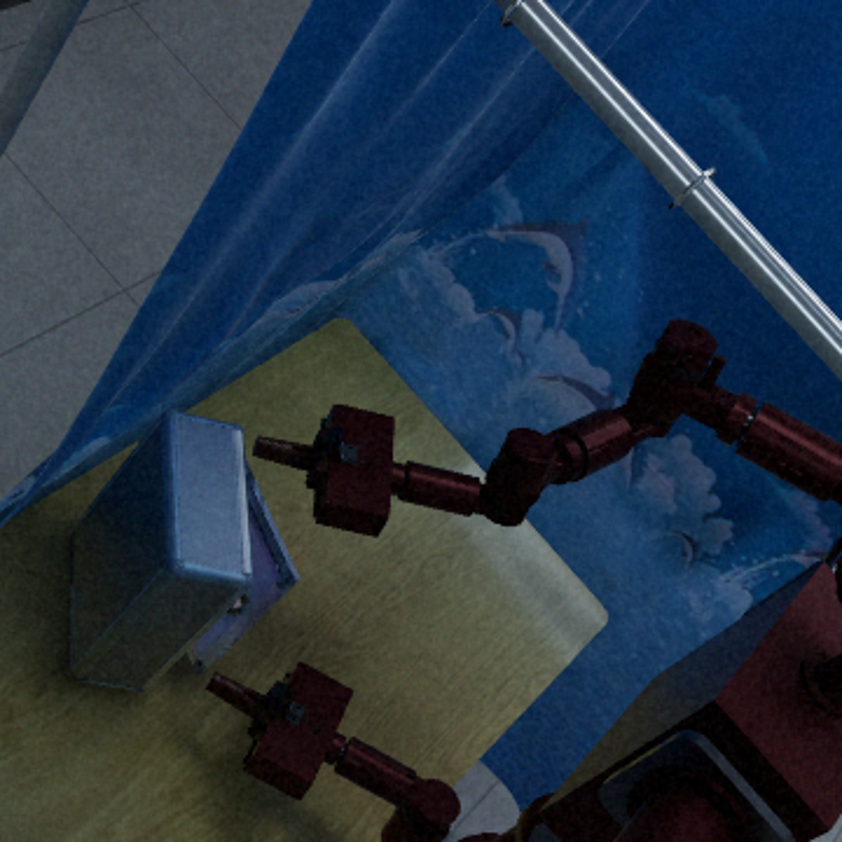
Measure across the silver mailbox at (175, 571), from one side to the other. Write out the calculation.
Real size ≈ 24.2 cm
Edge pixels: (98, 493), (240, 636)
Size in the image = sqrt((240 - 98)^2 + (636 - 493)^2) = 202 px
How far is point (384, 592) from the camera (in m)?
2.267
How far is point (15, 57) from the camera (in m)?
3.570
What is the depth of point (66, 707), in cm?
193.0
